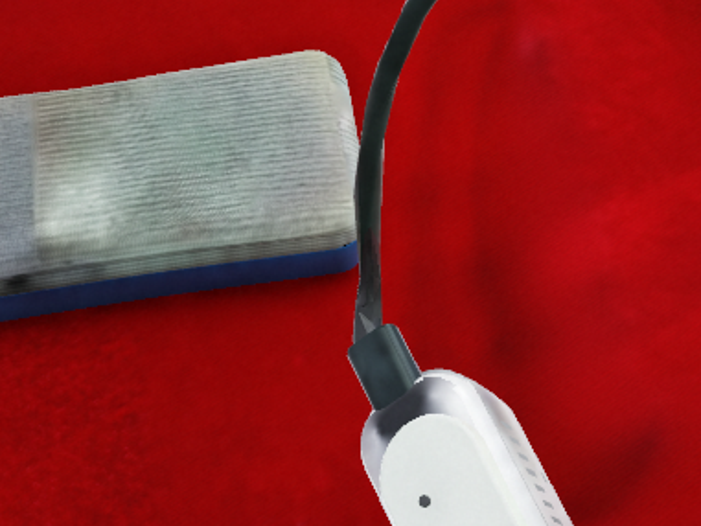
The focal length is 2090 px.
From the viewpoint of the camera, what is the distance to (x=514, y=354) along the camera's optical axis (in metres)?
0.525

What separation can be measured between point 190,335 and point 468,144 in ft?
0.299

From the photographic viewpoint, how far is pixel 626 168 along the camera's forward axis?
0.551m

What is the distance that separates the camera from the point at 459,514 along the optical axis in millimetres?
346

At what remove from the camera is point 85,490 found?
0.510 metres

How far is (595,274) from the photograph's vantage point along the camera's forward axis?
0.536m

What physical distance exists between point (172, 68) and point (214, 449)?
11.5 cm

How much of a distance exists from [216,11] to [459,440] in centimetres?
25.8

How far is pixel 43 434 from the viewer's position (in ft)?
1.699

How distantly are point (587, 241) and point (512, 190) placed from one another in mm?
25

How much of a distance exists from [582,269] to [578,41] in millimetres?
71

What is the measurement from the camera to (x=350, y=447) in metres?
0.514

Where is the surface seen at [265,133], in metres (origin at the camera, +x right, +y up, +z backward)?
(-0.021, 0.033, -0.526)

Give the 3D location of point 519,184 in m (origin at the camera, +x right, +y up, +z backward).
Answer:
(0.044, 0.020, -0.550)

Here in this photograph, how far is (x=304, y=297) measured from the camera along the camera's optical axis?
21.06 inches

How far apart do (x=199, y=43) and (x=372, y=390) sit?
0.762 feet

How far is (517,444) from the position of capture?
361mm

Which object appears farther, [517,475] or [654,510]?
[654,510]

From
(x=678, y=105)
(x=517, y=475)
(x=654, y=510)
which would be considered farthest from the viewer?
(x=678, y=105)

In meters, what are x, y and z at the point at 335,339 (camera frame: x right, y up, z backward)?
(-0.004, -0.019, -0.529)

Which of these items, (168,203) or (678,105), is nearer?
(168,203)

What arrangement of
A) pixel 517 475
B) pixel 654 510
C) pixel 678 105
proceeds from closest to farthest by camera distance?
pixel 517 475
pixel 654 510
pixel 678 105
